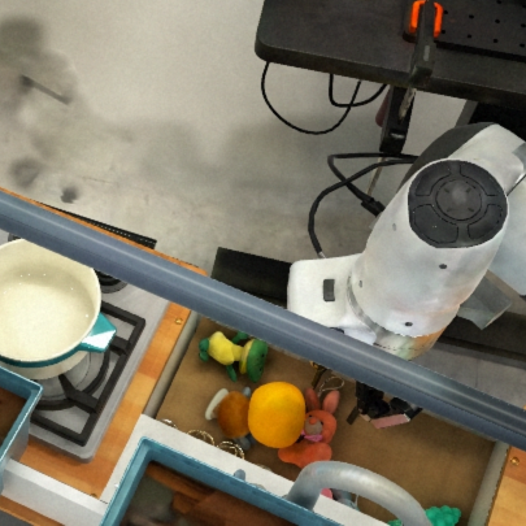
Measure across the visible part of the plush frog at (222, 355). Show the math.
Physical size ≈ 7.0 cm
Opposite edges: (199, 354), (266, 358)
Size in pixels = √((266 - 199)² + (358 - 354)²) = 67 px
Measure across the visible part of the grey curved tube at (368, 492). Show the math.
Physical size ≈ 9.3 cm
Opposite edges: (295, 480), (417, 501)
Size in pixels = √((417 - 295)² + (501 - 480)²) = 124 px
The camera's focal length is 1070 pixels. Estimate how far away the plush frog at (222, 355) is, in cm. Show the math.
Distance = focal length · physical size / size in pixels = 1070 · 7.0 / 67 = 111.8 cm
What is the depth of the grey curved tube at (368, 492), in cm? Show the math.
Distance = focal length · physical size / size in pixels = 1070 · 9.3 / 124 = 80.2 cm
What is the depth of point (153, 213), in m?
1.784
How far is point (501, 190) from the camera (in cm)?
76.2
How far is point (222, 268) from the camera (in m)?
1.695
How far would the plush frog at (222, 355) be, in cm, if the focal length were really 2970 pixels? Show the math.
Distance = focal length · physical size / size in pixels = 2970 · 7.0 / 67 = 310.3 cm
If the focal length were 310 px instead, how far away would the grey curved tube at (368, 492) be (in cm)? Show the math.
Distance = focal length · physical size / size in pixels = 310 · 9.3 / 124 = 23.2 cm
